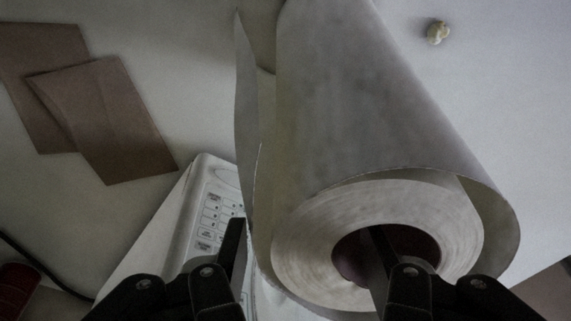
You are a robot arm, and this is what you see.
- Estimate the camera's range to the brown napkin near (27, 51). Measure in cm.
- About 38.1 cm.
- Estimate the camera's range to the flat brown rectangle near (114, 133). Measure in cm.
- About 44.3 cm.
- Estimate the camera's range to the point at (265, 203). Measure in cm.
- About 20.8 cm.
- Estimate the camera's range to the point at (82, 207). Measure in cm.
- About 52.8 cm.
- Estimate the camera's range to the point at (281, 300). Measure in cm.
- About 34.5 cm.
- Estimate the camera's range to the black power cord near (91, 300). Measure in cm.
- About 66.0 cm.
